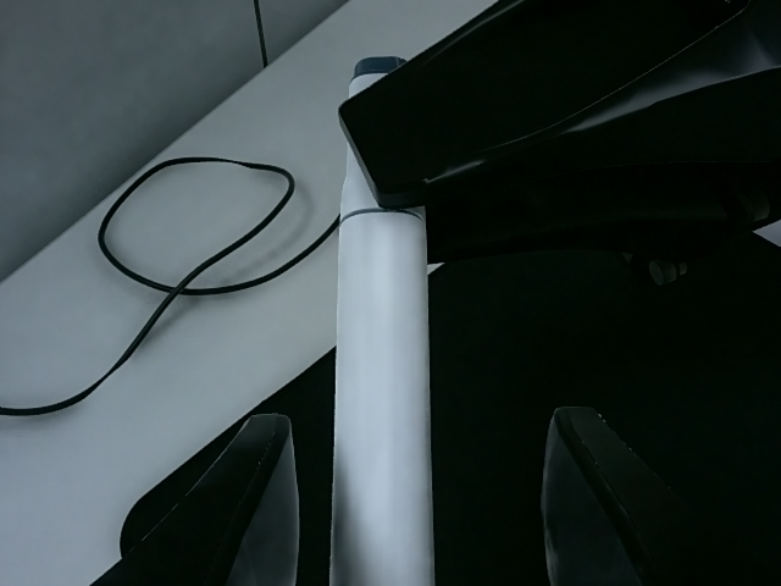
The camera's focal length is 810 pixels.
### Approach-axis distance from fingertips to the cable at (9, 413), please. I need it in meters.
0.144

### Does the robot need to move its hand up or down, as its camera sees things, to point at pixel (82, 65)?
up

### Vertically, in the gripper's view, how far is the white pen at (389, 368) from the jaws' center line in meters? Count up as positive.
+0.010

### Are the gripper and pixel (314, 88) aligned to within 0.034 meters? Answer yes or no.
no

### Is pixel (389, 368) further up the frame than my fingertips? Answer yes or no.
yes

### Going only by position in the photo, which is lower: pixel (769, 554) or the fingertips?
pixel (769, 554)

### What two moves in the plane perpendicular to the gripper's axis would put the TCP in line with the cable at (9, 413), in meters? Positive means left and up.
(+0.143, -0.086)

